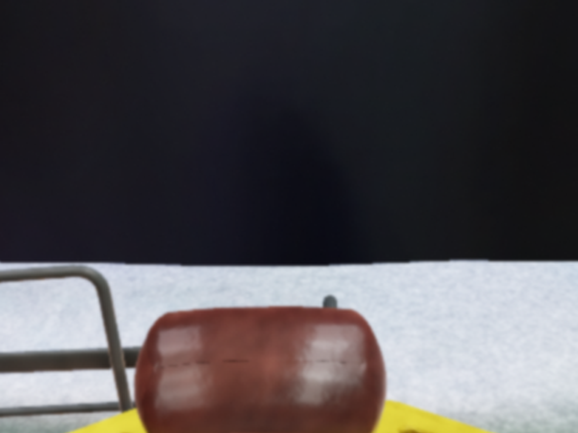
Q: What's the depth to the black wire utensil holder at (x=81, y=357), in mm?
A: 208 mm.
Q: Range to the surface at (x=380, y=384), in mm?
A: 60 mm.
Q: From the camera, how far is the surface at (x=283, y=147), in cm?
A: 117.9 cm.
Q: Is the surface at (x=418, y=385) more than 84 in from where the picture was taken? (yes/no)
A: No.
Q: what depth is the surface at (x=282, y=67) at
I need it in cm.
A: 112.1 cm.
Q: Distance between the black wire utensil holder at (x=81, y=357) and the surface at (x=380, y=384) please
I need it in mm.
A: 159 mm.
